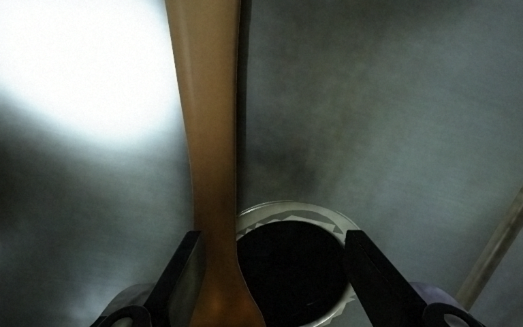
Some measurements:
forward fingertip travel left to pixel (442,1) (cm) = 2.0
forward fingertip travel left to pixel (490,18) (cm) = 2.1
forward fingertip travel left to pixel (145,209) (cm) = 1.4
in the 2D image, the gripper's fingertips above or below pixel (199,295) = above
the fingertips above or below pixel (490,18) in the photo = below
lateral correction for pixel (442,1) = right
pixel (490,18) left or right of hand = right
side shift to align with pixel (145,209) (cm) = left 7.0
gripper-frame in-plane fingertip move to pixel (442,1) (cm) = right 7.6, up 11.0
